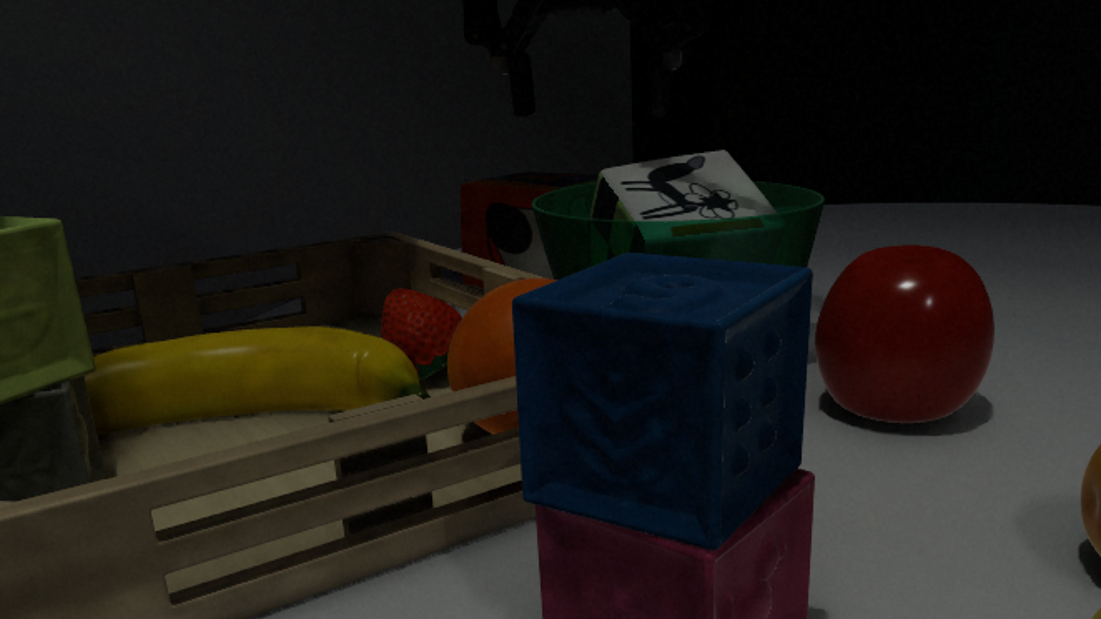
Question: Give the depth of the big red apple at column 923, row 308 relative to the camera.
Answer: 0.388 meters

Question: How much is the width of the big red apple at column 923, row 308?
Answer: 0.074 meters

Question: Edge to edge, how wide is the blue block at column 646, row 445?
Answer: 0.076 meters

